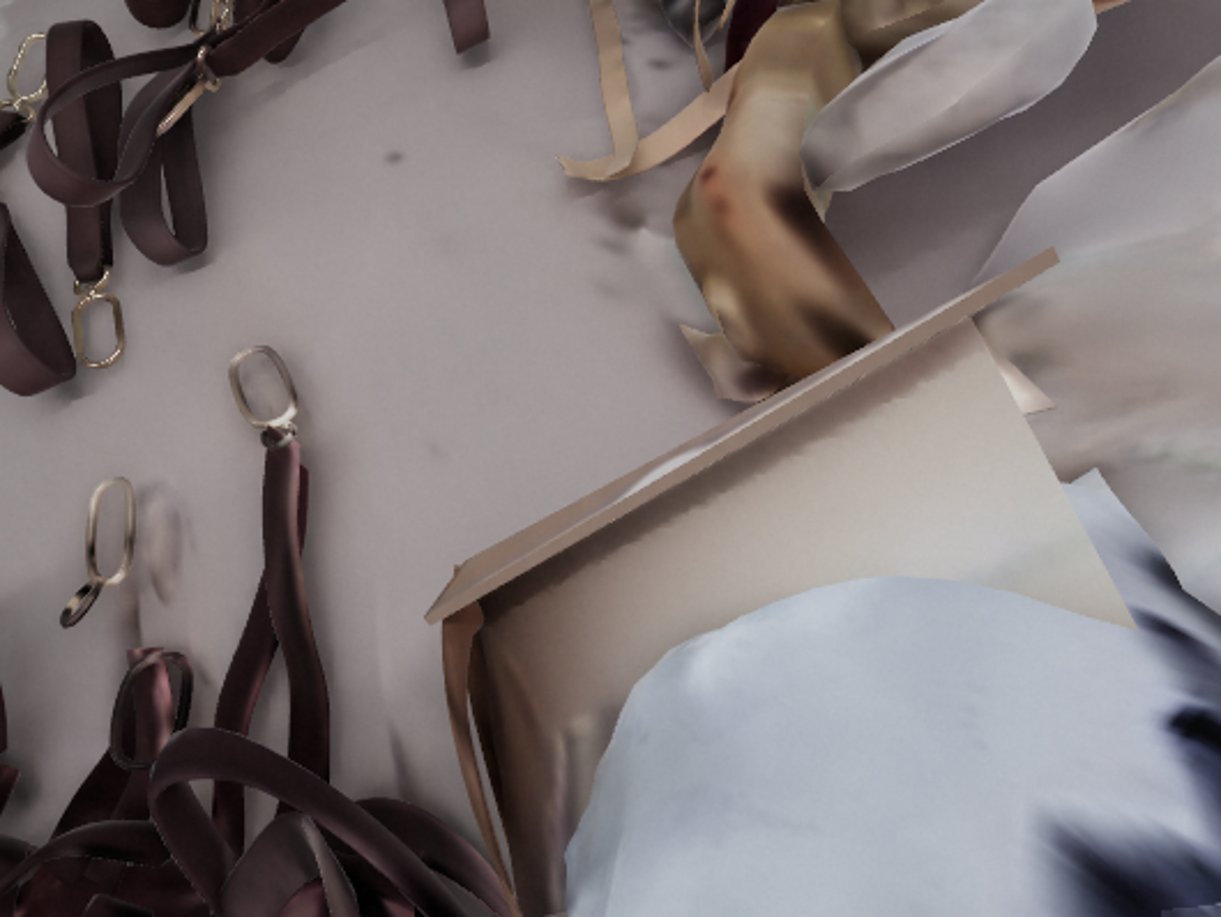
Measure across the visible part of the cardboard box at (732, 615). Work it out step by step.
True span ≈ 15.4 cm
Opposite edges: (491, 734), (1047, 461)
Apparent span = √((1047 − 491)² + (734 − 461)²) = 619 px
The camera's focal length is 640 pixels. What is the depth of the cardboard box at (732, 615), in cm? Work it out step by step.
Depth = focal length × true span ÷ apparent span = 640 × 15.4 ÷ 619 = 15.9 cm
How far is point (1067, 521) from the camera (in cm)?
12.9
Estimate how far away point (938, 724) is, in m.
0.120
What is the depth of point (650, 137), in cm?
30.5
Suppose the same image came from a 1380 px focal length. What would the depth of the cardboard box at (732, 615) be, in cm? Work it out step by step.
Depth = focal length × true span ÷ apparent span = 1380 × 15.4 ÷ 619 = 34.3 cm
